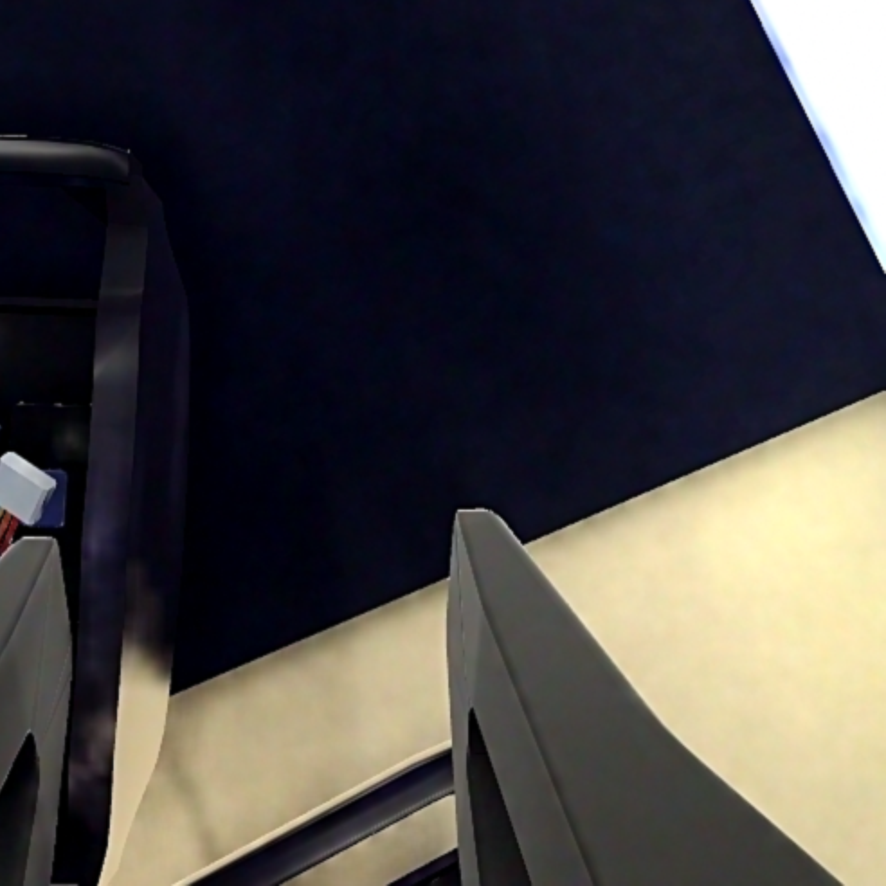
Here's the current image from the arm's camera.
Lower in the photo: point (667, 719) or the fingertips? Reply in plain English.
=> In the photo, point (667, 719) appears lower than the fingertips.
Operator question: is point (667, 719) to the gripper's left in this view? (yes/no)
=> no
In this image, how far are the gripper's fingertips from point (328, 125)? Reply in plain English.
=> Distance from the fingertips to point (328, 125): 0.174 meters.
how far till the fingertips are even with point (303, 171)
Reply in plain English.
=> In the gripper's forward direction, the gap from the tips to point (303, 171) measures 0.162 meters.
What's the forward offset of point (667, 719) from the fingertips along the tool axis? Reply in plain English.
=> For the fingertips to be even with point (667, 719), the arm must advance 0.088 meters.
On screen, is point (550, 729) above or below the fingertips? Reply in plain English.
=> In the photo, point (550, 729) is below the fingertips.
